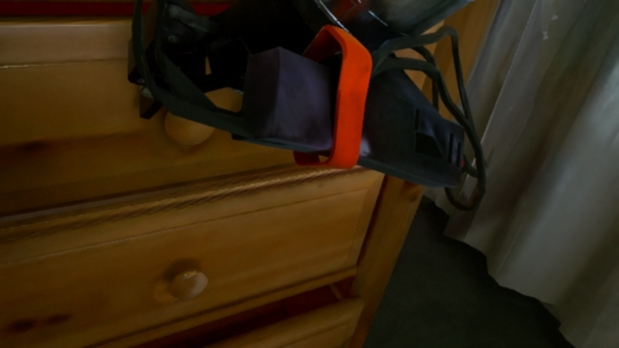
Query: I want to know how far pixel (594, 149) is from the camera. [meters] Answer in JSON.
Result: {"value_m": 0.869}
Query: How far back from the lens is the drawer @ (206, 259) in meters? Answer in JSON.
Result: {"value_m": 0.517}
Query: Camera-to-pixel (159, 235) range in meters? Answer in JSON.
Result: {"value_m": 0.462}
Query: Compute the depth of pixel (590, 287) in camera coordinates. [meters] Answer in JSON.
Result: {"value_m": 0.949}
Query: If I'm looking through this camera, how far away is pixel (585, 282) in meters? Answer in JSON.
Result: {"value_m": 0.985}
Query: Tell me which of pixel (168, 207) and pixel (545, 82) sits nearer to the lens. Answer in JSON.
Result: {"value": "pixel (168, 207)"}
